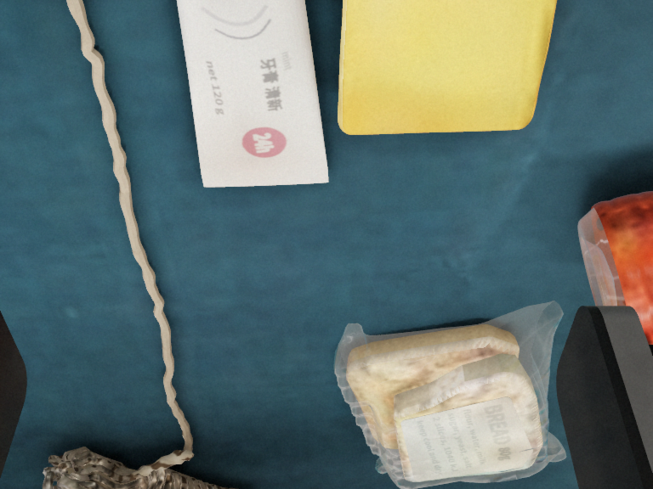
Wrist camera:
What lateral correction lines the TCP up with the white toothpaste tube seen at x=241, y=56?
Answer: Estimate: 2.4 cm left.
need to line the fingers up with the rope cord seen at x=166, y=341, which way, left or right?
Answer: It's left for the rope cord seen at x=166, y=341.
I need to line up with the surface at x=53, y=442. How far sideways?
Answer: Should be 16.3 cm left.
fingertips to the rope cord seen at x=166, y=341, forward component along the gripper's pointing direction only?
Answer: Estimated 16.9 cm.
So is the surface at x=53, y=19 left of the fingers, or right of them?
Answer: Looks like left.
Where is the surface at x=645, y=244 left-right relative to the gripper fingers, and how far?
Answer: Roughly 12.9 cm right.
